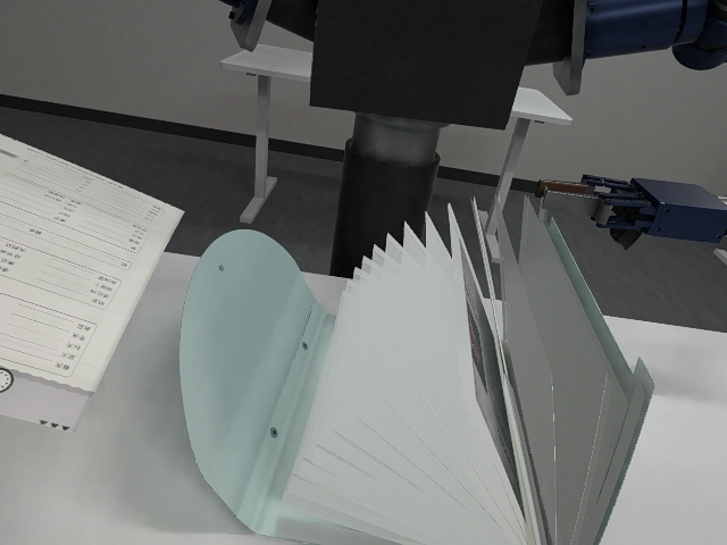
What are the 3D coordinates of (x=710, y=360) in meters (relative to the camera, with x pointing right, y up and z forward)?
(0.535, -0.136, 0.762)

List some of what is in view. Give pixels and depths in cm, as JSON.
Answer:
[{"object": "light teal accordion folder", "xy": [375, 397], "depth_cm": 40.6}]

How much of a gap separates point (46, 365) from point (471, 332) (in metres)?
0.343

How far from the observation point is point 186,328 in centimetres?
42.9

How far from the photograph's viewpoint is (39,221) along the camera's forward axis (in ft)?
1.404

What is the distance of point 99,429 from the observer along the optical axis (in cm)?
50.4

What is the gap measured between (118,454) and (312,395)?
207 millimetres

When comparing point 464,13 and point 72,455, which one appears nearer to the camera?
point 72,455

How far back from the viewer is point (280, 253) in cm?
63.9

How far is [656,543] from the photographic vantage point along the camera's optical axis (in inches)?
19.01

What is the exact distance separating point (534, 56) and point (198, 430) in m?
0.668

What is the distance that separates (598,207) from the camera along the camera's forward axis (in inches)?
21.69

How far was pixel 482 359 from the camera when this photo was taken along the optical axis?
1.554 ft

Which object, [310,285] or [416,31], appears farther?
[310,285]

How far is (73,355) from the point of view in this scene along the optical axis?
14.42 inches

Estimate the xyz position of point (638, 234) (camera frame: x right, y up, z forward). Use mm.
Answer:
(324, 45, 582)

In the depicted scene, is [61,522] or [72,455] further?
[72,455]

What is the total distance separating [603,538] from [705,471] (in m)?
0.188
